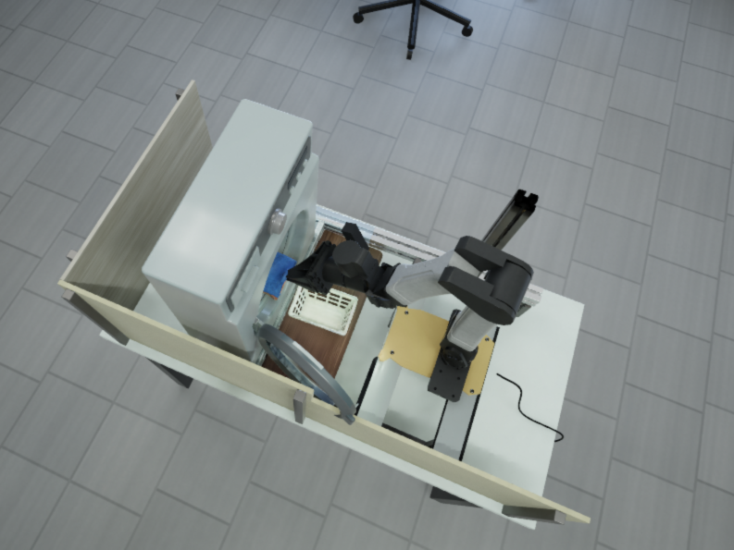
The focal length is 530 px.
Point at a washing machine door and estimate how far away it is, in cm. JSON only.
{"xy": [290, 360], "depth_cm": 109.3}
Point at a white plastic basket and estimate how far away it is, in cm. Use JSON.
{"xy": [333, 314], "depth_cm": 129.8}
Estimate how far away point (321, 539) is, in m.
1.866
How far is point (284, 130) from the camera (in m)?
0.939
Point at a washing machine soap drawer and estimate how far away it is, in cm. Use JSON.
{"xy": [251, 275], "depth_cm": 88.0}
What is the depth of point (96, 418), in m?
2.027
